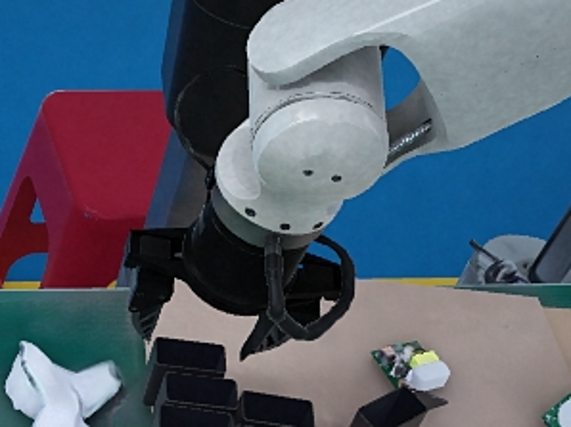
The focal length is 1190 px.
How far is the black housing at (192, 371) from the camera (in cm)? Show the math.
Actual size ≈ 6.3 cm
Edges: (144, 371), (225, 371)
Size in the image = 225 - 144 = 81 px
Depth = focal length · actual size / size in the image = 1190 · 6.3 / 81 = 92.6 cm
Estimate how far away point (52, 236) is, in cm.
159.8
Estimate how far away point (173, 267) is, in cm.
77.1
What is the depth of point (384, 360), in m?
0.993
